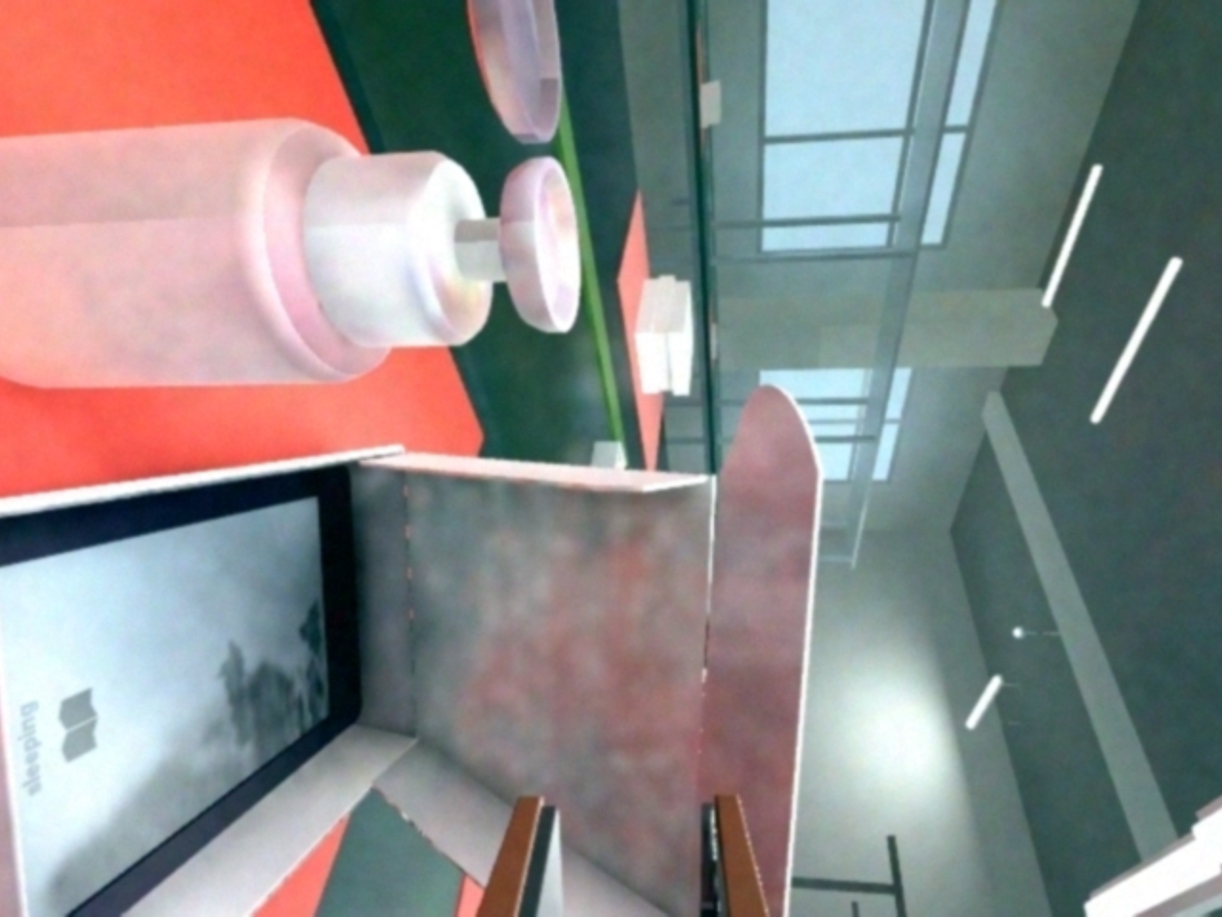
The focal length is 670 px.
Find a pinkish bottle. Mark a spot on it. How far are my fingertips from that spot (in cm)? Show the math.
Where the fingertips would meet: at (629, 855), depth ~ 12.7 cm
Pinkish bottle: at (163, 285), depth ~ 13.6 cm
Ahead = object depth - fingertip depth = 13.6 - 12.7 = 0.9 cm
Right of the fingertips ~ -9.5 cm
Down from the fingertips ~ -11.0 cm
Distance = sqrt(ahead**2 + right**2 + down**2) = sqrt(0.9**2 + (-9.5)**2 + (-11.0)**2) = 14.6 cm
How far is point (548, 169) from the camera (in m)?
0.146
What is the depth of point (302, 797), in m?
0.255
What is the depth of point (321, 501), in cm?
27.3
